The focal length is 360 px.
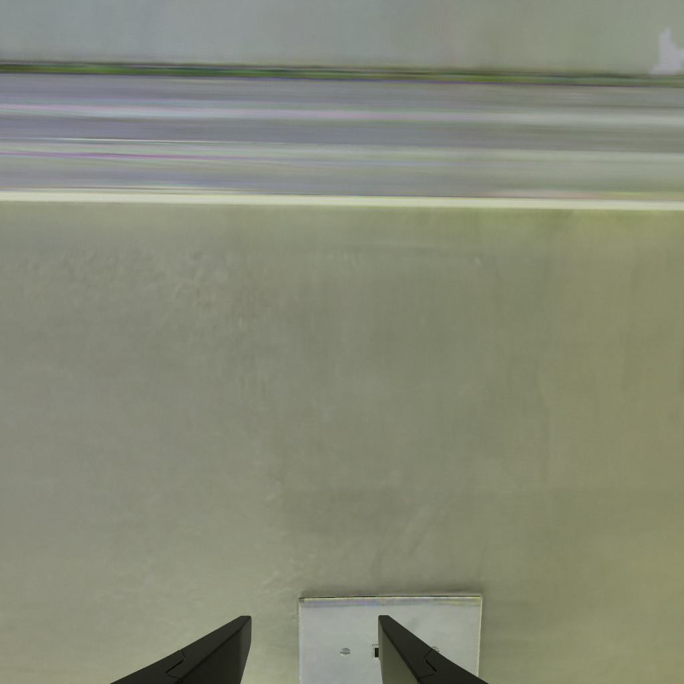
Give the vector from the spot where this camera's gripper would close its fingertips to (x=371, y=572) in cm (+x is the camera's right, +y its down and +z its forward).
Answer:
(3.0, 4.7, 10.4)

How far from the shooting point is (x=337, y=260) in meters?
0.21

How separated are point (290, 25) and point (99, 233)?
6.32 inches

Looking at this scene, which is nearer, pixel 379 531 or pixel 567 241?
pixel 567 241

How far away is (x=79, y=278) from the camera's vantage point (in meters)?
0.21

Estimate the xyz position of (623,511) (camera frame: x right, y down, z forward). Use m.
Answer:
(0.186, 0.112, 0.237)

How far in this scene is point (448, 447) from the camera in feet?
0.75

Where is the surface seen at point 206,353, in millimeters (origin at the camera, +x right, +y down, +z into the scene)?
(-84, 7, 221)

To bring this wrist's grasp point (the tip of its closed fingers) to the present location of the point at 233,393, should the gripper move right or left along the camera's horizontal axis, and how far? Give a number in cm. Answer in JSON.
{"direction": "left", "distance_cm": 5.8}

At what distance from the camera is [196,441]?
0.23 metres

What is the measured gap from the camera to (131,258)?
0.699 ft

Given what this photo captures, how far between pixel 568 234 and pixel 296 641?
319 mm

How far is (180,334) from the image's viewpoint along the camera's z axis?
0.22 m

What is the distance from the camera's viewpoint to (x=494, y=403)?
0.23 metres

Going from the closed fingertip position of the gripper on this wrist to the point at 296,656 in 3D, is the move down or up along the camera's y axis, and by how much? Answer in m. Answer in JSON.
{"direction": "down", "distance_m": 0.110}

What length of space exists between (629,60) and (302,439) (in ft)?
0.95

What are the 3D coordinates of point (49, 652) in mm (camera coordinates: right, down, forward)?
(-200, 213, 245)

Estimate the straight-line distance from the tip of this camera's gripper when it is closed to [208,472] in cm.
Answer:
12.3

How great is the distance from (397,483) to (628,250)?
0.20 m

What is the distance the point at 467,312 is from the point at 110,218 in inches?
8.66

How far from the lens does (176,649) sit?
24.5 cm

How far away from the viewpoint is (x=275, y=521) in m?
0.23

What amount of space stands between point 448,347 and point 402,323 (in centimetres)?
3.2

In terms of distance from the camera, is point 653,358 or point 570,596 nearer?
point 653,358
